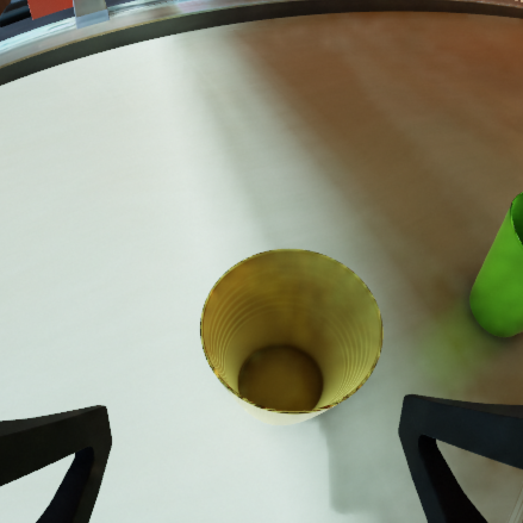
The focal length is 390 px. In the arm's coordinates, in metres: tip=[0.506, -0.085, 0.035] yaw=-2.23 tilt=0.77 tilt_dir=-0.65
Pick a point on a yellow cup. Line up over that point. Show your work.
Yellow cup: at (329, 346)
Where the gripper would land: (254, 462)
Error right in the image ~ 0.043 m
Error up in the image ~ 0.061 m
Image right, in the arm's axes = (cos(yaw), sin(yaw)) = (cos(-2.23), sin(-2.23)) = (-0.612, -0.790)
Image up, in the arm's axes = (-sin(yaw), cos(yaw)) = (0.790, -0.612)
Move = error right * image right + error up * image up = 0.043 * (-0.612, -0.790) + 0.061 * (0.790, -0.612) = (0.022, -0.071) m
Goal = tip + move = (0.506, -0.085) + (0.022, -0.071) = (0.528, -0.156) m
Distance to move = sqrt(0.022**2 + (-0.071)**2) = 0.074 m
Lined up before the move (within 0.02 m)? 0.074 >= 0.02, so no
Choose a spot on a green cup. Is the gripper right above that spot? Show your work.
Green cup: at (517, 268)
Where the gripper would land: (254, 462)
Error right in the image ~ 0.152 m
Error up in the image ~ 0.080 m
Image right, in the arm's axes = (cos(yaw), sin(yaw)) = (cos(-2.23), sin(-2.23)) = (-0.612, -0.790)
Image up, in the arm's axes = (-sin(yaw), cos(yaw)) = (0.790, -0.612)
Move = error right * image right + error up * image up = 0.152 * (-0.612, -0.790) + 0.080 * (0.790, -0.612) = (-0.030, -0.169) m
Goal = tip + move = (0.506, -0.085) + (-0.030, -0.169) = (0.476, -0.254) m
Distance to move = sqrt((-0.030)**2 + (-0.169)**2) = 0.172 m
Lined up (within 0.02 m)? 0.172 >= 0.02, so no
